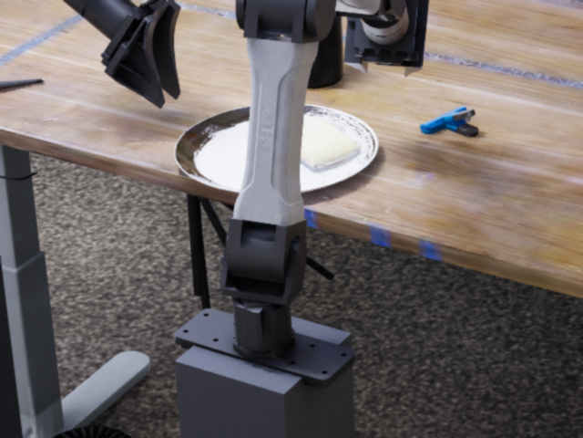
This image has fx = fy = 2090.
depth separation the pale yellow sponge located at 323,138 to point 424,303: 1.4 meters
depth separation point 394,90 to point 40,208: 1.6 meters
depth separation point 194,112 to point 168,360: 1.1 meters
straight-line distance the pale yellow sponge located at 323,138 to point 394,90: 0.2 meters
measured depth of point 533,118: 2.8 meters
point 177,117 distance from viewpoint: 2.8 meters
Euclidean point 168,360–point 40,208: 0.7 meters
